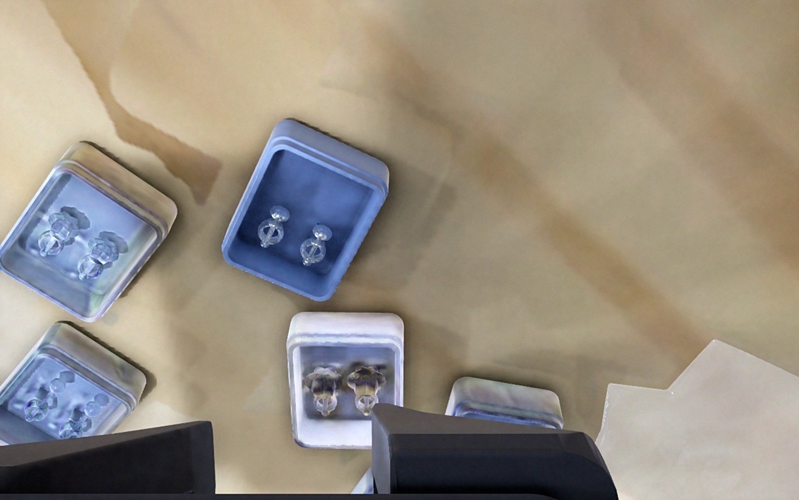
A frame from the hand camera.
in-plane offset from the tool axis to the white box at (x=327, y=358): right by 0.4 cm and up by 1.0 cm
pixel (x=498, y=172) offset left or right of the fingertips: right by 3.4 cm
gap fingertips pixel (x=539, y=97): 7.1 cm
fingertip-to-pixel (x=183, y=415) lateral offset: left by 2.4 cm
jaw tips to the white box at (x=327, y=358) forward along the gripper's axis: 1.7 cm
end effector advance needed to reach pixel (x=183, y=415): 2.4 cm
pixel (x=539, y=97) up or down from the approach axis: up
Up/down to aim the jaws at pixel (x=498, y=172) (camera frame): up
